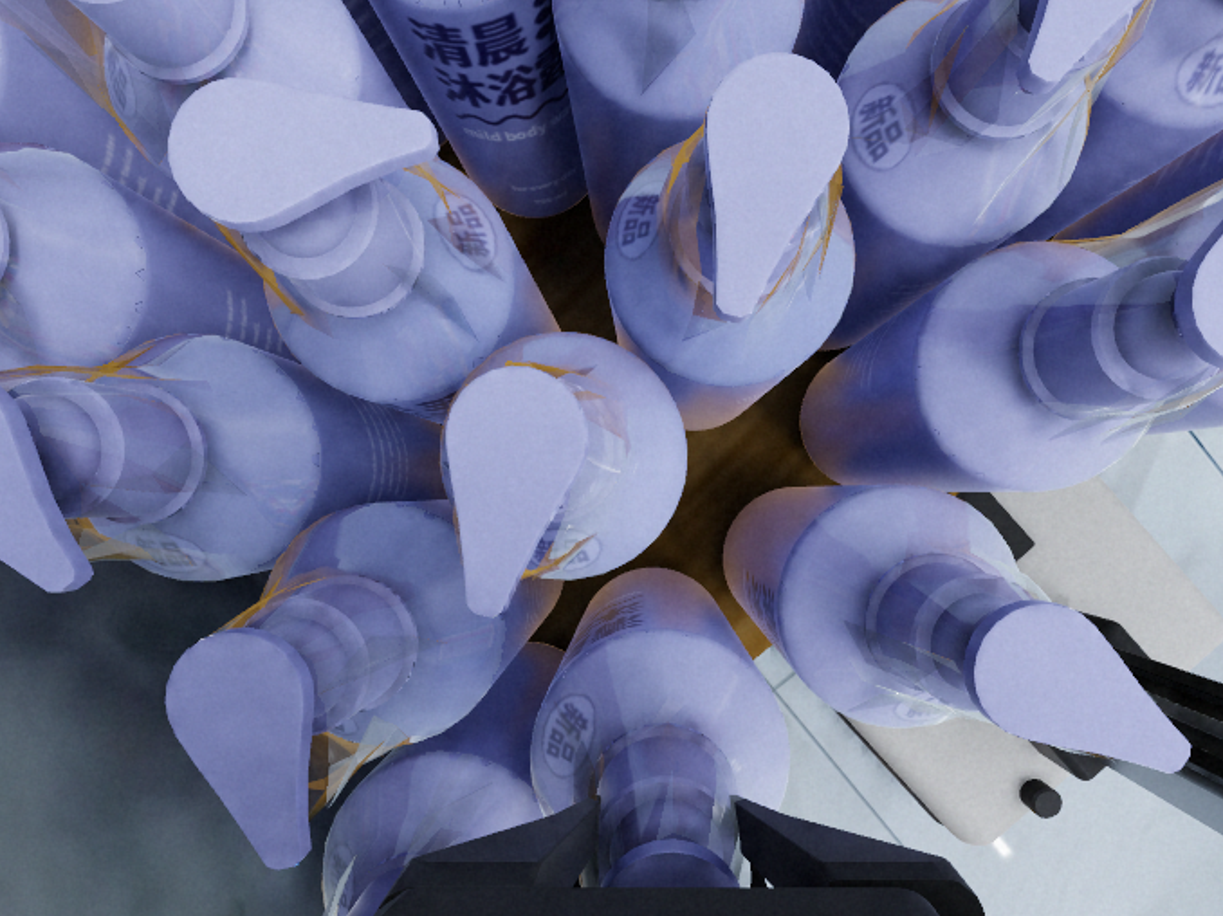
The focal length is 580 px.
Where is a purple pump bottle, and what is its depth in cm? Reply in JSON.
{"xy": [551, 502], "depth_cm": 12.1}
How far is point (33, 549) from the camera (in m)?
0.12
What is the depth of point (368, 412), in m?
0.24
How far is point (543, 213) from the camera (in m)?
0.32
